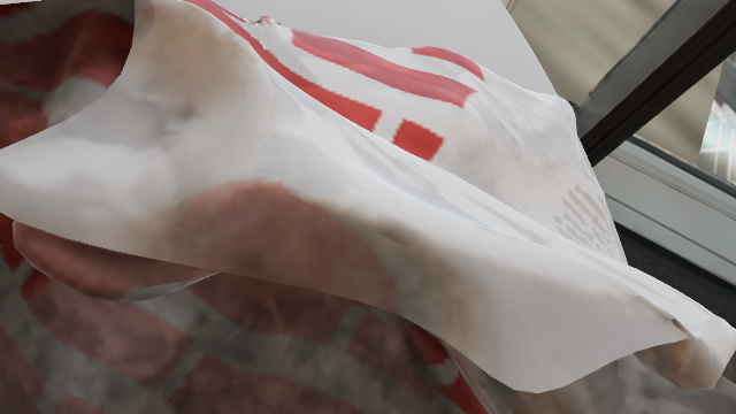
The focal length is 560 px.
> Can you estimate how far the spot at pixel [178, 299] is from the spot at pixel [598, 297]?
(A) 182 millimetres
(B) 398 millimetres
(A)
> Can you tell how far the spot at pixel [490, 205] is from the camera?
(A) 66 millimetres
(B) 115 millimetres
(B)
> Which has the larger depth value, the spot at pixel [83, 93] or the spot at pixel [178, 299]?
(A) the spot at pixel [178, 299]
(B) the spot at pixel [83, 93]
(A)
> Where along the depth axis is the spot at pixel [375, 405], counting from the camera?
(A) 213 millimetres
(B) 127 millimetres
(C) 76 millimetres
(D) 45 millimetres
(A)
> Could you estimate how far the spot at pixel [416, 404] is from the camera?
(A) 329 millimetres
(B) 150 millimetres
(C) 222 millimetres
(C)
> Along the viewing direction, how far away is the spot at pixel [293, 265]?
(A) 52 millimetres
(B) 77 millimetres
(B)
> What's the range from the camera to the spot at pixel [598, 297]?
(A) 129 millimetres
(B) 227 millimetres
(C) 73 millimetres
(C)
> Calculate the distance from the spot at pixel [83, 93] to the spot at pixel [416, 404].
(A) 29 millimetres
(B) 94 millimetres
(C) 170 millimetres
(D) 52 millimetres
(C)
